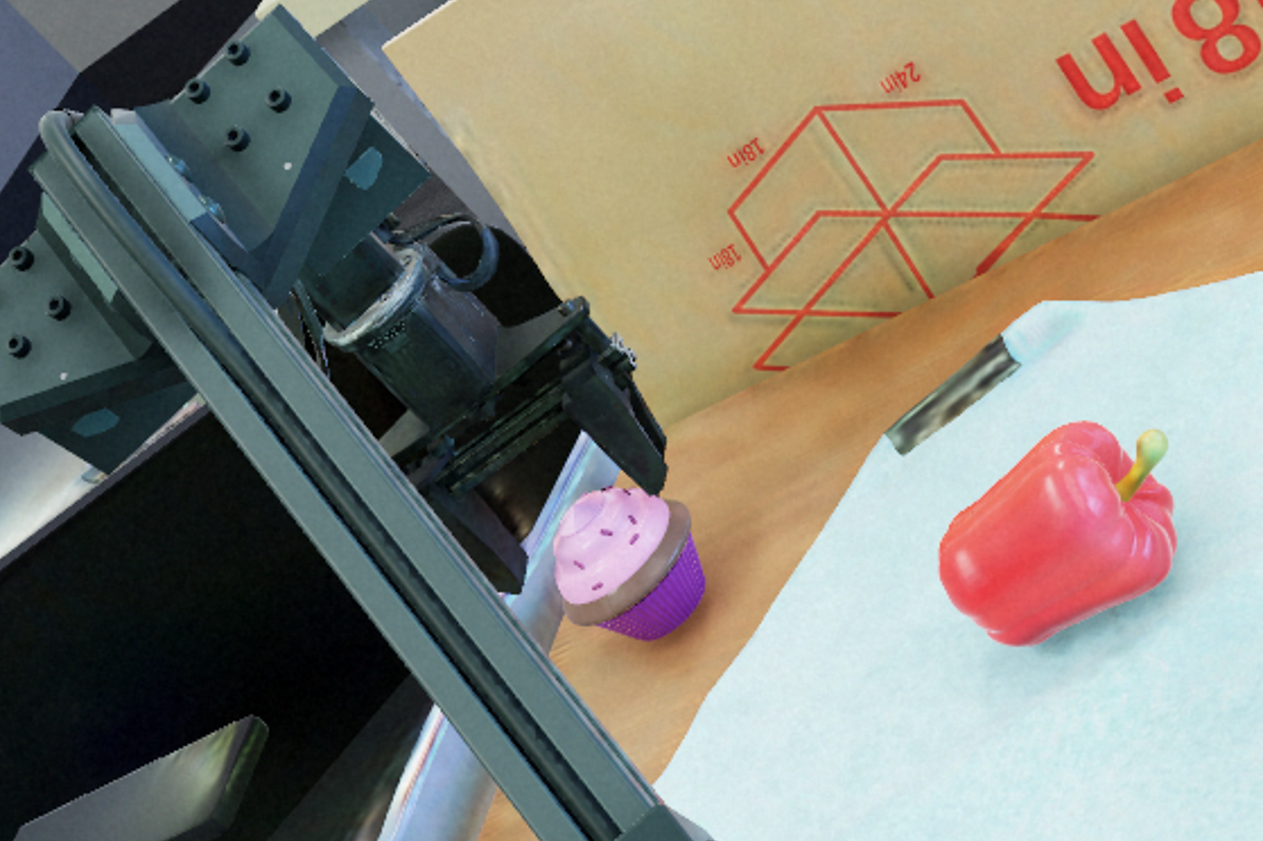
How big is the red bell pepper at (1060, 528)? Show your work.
Physical span ≈ 6.4 cm
Edge pixels: (942, 587), (1158, 481)
Span in the image = √((1158 − 942)² + (587 − 481)²) = 241 px
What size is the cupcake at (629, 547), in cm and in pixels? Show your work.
Physical span ≈ 4.9 cm
Edge pixels: (629, 488), (629, 637)
Span in the image = 637 − 488 = 149 px
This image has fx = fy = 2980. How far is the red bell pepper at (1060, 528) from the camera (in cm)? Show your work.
Distance = focal length × physical span ÷ span in the image = 2980 × 6.4 ÷ 241 = 79.1 cm
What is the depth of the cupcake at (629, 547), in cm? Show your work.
Distance = focal length × physical span ÷ span in the image = 2980 × 4.9 ÷ 149 = 98.0 cm
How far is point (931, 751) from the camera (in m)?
0.820
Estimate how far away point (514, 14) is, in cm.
102.8
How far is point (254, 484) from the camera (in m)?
1.725
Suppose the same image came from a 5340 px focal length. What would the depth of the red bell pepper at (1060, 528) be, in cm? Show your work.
Distance = focal length × physical span ÷ span in the image = 5340 × 6.4 ÷ 241 = 141.8 cm
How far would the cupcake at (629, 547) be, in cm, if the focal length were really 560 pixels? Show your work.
Distance = focal length × physical span ÷ span in the image = 560 × 4.9 ÷ 149 = 18.4 cm
